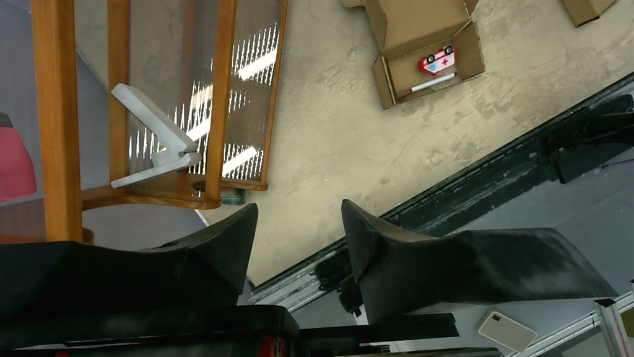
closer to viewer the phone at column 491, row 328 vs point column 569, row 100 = point column 569, row 100
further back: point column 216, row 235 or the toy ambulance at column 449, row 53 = the toy ambulance at column 449, row 53
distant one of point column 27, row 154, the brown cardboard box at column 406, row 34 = the brown cardboard box at column 406, row 34
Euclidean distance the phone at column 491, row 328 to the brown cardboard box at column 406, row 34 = 0.749 metres
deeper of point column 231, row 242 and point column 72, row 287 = point column 231, row 242
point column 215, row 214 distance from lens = 0.441 metres
